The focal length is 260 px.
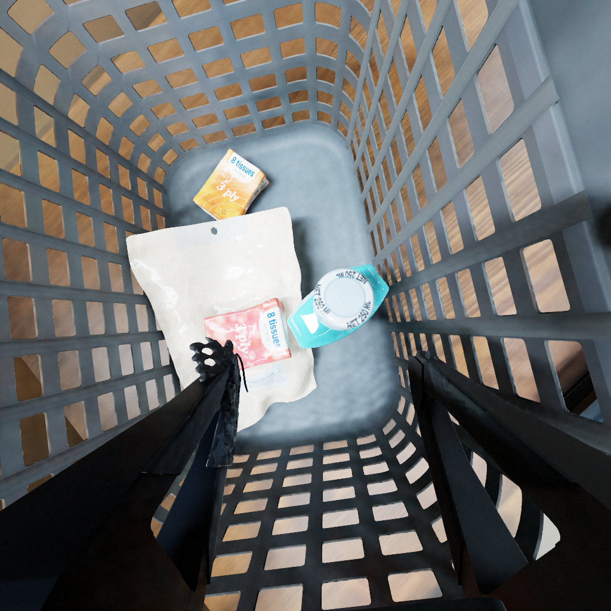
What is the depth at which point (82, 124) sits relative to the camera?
1.251 ft

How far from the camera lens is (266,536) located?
175 mm

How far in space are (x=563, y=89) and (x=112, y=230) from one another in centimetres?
45.3

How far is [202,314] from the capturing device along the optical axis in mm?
260

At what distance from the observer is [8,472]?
13.8 centimetres

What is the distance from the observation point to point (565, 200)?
79mm

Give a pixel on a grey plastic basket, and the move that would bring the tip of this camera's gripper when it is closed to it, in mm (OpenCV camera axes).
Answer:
(547, 51), offset (64, -100, -27)

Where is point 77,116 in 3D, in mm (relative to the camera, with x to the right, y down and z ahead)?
(-334, -277, 383)

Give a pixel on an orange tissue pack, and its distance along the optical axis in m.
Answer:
[237, 180], 0.306 m

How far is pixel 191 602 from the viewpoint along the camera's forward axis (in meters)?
0.063

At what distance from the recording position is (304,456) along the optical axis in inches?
10.16

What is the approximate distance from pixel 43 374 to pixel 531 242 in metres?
0.262

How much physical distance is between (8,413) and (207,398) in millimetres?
156

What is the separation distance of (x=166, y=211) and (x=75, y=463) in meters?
0.329

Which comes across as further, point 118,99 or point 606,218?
point 118,99

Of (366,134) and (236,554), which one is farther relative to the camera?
(366,134)

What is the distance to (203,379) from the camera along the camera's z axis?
0.081 metres

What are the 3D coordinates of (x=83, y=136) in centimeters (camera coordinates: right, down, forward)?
(-18.9, -14.3, 22.2)

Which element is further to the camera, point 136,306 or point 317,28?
point 136,306
